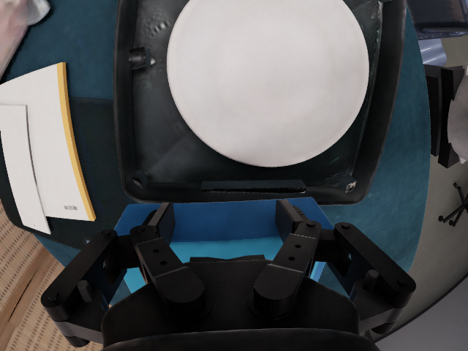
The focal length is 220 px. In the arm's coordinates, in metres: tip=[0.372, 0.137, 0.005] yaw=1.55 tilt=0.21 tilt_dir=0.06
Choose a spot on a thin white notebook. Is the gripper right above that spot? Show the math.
Thin white notebook: pixel (50, 146)
Where the gripper would land: (221, 159)
Offset right in the picture ≈ -0.218 m
Offset up in the picture ≈ 0.032 m
Picture right, in the arm's axes = (cos(yaw), sin(yaw)) = (cos(1.55), sin(1.55)) = (0.021, 1.000)
Picture up, in the arm's axes = (-sin(yaw), cos(yaw)) = (-1.000, 0.021)
Move = offset right * picture right + offset up * picture up = -0.218 * (0.021, 1.000) + 0.032 * (-1.000, 0.021) = (-0.037, -0.217) m
Goal = tip + move = (0.372, 0.137) + (-0.037, -0.217) = (0.335, -0.080) m
Length of the move = sqrt((-0.037)^2 + (-0.217)^2) = 0.220 m
Lined up (within 0.02 m)? 0.220 >= 0.02, so no
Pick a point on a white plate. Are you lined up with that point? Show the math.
White plate: pixel (236, 91)
Where the gripper would land: (221, 159)
Offset right in the picture ≈ 0.016 m
Offset up in the picture ≈ 0.074 m
Picture right, in the arm's axes = (cos(yaw), sin(yaw)) = (cos(1.55), sin(1.55)) = (0.021, 1.000)
Picture up, in the arm's axes = (-sin(yaw), cos(yaw)) = (-1.000, 0.021)
Move = offset right * picture right + offset up * picture up = 0.016 * (0.021, 1.000) + 0.074 * (-1.000, 0.021) = (-0.074, 0.018) m
Goal = tip + move = (0.372, 0.137) + (-0.074, 0.018) = (0.298, 0.155) m
Length of the move = sqrt((-0.074)^2 + 0.018^2) = 0.076 m
Lined up (within 0.02 m)? 0.076 >= 0.02, so no
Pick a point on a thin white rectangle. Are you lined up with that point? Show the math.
Thin white rectangle: pixel (23, 165)
Where the gripper would land: (221, 159)
Offset right in the picture ≈ -0.285 m
Offset up in the picture ≈ 0.013 m, ignoring height (the point only appears below the landing spot because of the viewpoint)
Picture right, in the arm's axes = (cos(yaw), sin(yaw)) = (cos(1.55), sin(1.55)) = (0.021, 1.000)
Picture up, in the arm's axes = (-sin(yaw), cos(yaw)) = (-1.000, 0.021)
Move = offset right * picture right + offset up * picture up = -0.285 * (0.021, 1.000) + 0.013 * (-1.000, 0.021) = (-0.019, -0.285) m
Goal = tip + move = (0.372, 0.137) + (-0.019, -0.285) = (0.353, -0.148) m
Length of the move = sqrt((-0.019)^2 + (-0.285)^2) = 0.286 m
Lined up (within 0.02 m)? 0.286 >= 0.02, so no
